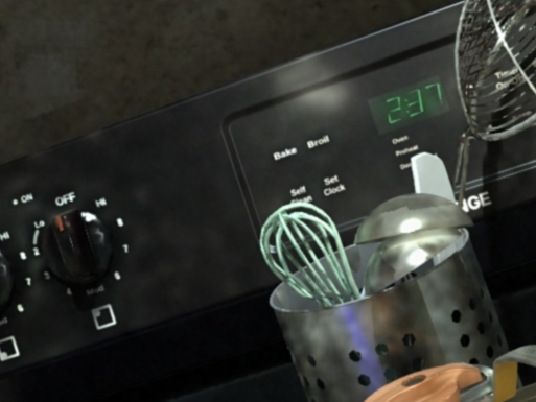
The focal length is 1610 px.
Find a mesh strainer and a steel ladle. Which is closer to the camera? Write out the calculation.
Mesh strainer: at (522, 10), depth ≈ 99.0 cm
Steel ladle: at (428, 209), depth ≈ 83.0 cm
Comparison: 83.0 < 99.0
Closer to the camera: steel ladle
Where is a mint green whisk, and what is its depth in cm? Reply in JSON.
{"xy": [280, 219], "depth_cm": 86.8}
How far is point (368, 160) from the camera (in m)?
1.049
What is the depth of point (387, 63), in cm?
104.5
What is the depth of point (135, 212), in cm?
108.6
